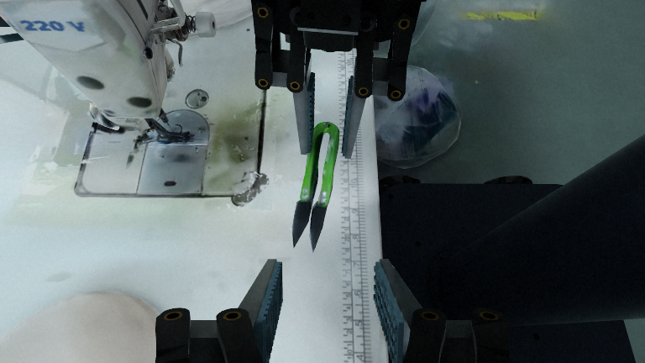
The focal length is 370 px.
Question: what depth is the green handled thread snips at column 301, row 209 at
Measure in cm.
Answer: 27.6

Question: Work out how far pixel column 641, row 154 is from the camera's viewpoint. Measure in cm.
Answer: 29.3

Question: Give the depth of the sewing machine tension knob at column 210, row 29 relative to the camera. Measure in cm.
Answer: 29.1

